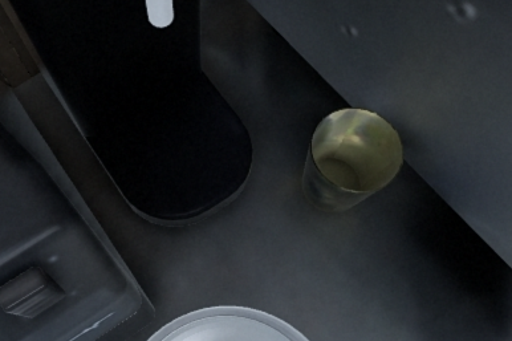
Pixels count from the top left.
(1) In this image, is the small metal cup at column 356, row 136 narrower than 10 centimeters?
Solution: yes
